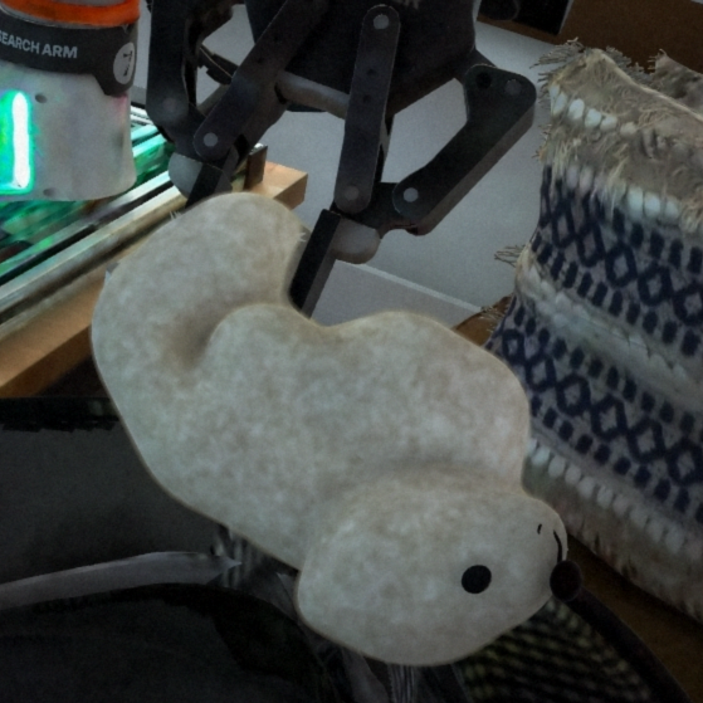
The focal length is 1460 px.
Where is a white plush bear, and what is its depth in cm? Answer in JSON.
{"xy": [390, 541], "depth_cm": 38.8}
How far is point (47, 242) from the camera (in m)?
1.17
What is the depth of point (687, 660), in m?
1.28
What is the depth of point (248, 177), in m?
1.42
